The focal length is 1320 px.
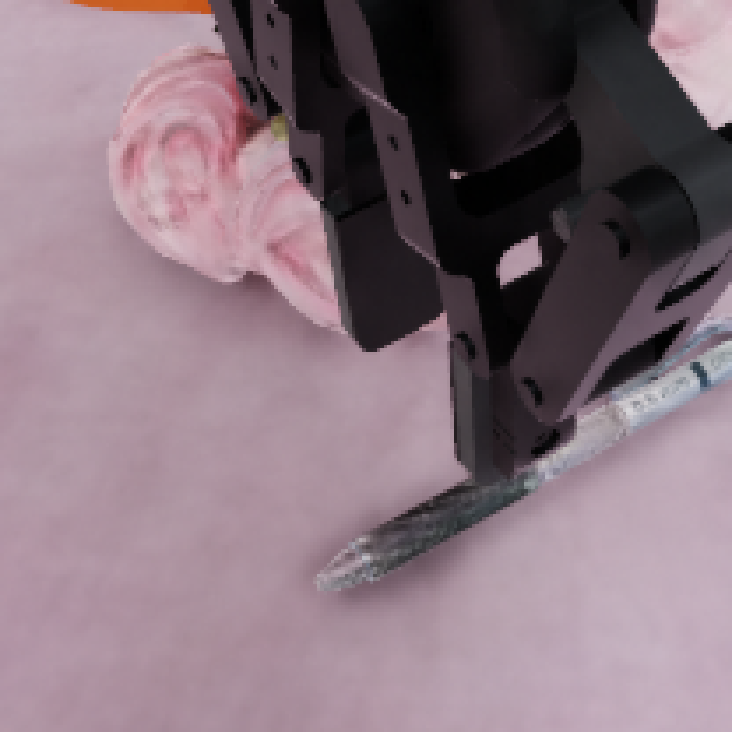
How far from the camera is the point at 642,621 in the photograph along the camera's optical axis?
0.284 meters

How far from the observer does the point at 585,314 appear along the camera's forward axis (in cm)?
17.3

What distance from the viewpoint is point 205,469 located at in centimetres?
32.1

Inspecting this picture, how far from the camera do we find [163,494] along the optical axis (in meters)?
0.317

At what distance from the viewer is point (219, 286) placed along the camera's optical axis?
1.187 feet

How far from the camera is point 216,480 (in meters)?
0.318

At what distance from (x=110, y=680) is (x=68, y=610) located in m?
0.021

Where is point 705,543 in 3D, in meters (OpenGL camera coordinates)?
(0.078, -0.041, -0.297)

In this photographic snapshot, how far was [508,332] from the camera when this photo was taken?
0.210 m

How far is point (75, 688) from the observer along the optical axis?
28.4cm

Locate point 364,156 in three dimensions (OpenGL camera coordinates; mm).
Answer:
(0, 37, -244)

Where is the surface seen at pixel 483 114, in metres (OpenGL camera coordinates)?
(0.016, 0.032, -0.176)

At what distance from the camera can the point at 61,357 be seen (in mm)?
348
